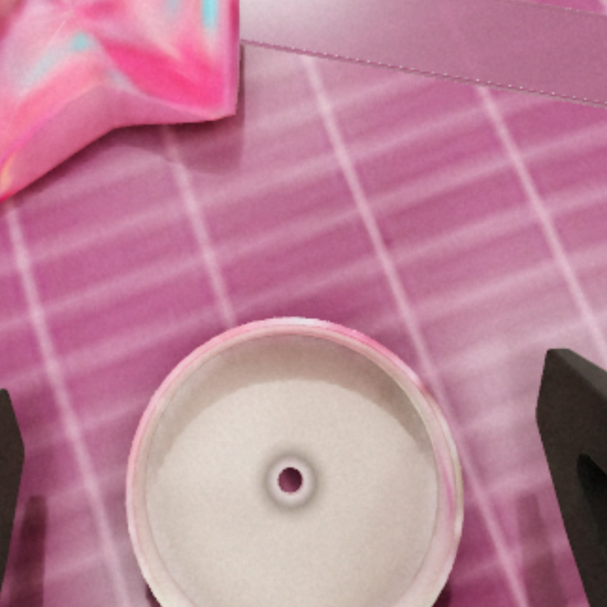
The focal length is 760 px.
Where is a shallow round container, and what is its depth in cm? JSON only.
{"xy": [353, 421], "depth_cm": 12.9}
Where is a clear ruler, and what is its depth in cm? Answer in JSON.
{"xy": [391, 32], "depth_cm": 14.7}
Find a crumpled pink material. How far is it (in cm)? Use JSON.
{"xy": [140, 12], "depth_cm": 13.8}
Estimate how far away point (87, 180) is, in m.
0.146
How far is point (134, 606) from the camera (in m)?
0.125
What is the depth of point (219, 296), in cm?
13.9
